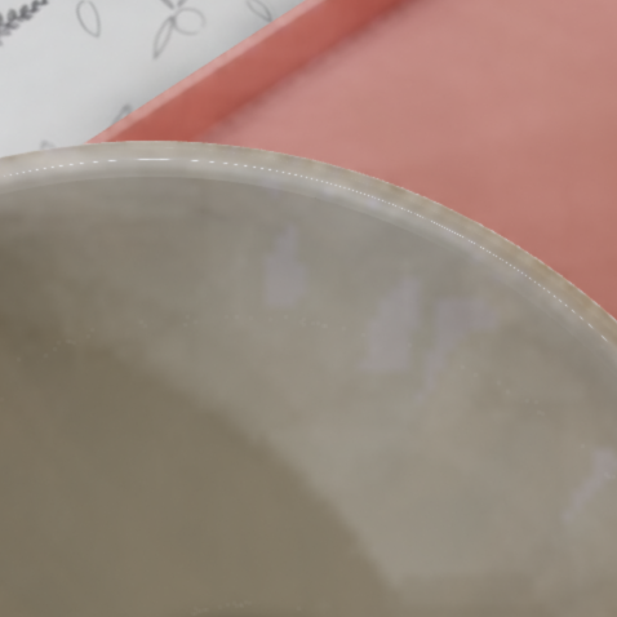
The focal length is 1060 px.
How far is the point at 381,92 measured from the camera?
217 millimetres

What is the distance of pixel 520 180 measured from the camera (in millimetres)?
208

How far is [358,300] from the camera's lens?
82 mm

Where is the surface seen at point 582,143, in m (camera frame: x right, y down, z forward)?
(0.053, -0.032, 0.212)

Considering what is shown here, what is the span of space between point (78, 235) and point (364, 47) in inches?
6.00

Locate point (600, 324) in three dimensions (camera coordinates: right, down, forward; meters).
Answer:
(0.018, 0.001, 0.068)

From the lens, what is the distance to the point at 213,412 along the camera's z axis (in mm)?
107

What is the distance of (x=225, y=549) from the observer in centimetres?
13.6

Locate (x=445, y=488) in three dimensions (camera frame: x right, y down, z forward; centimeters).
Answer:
(1.3, 1.7, 10.0)

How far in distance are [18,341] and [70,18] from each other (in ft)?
0.506

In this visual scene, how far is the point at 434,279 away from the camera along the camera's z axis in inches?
2.93

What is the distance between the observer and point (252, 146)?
0.211 meters

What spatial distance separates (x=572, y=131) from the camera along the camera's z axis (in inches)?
8.39

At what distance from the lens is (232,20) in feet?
0.747

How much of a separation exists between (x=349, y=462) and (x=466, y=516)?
0.014 m
